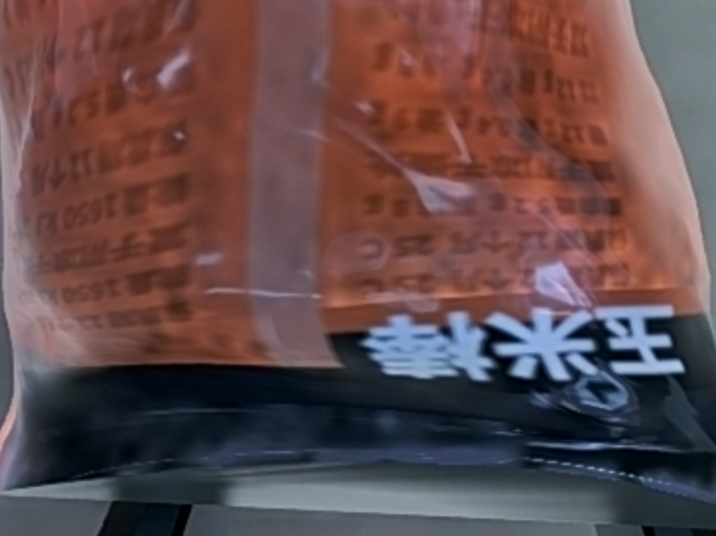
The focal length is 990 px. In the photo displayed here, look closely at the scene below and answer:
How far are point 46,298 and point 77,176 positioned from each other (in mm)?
18

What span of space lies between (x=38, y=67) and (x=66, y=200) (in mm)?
15

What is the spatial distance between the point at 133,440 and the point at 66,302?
24mm

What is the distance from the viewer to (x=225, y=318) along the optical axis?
11.2cm

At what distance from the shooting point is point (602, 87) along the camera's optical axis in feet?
0.377

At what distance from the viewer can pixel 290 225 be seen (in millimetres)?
108

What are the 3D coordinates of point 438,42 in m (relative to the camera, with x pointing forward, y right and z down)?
(0.103, 0.009, -0.024)

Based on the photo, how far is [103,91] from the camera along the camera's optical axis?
104 mm

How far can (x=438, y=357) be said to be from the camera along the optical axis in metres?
0.112

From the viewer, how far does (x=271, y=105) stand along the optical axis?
102 millimetres

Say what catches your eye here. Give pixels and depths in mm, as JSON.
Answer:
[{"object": "orange snack bag", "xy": [247, 201], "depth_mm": 107}]

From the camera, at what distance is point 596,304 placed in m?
0.115

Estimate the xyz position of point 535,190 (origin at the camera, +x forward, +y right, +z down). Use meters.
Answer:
(0.109, 0.020, -0.009)

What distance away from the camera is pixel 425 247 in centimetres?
10.8
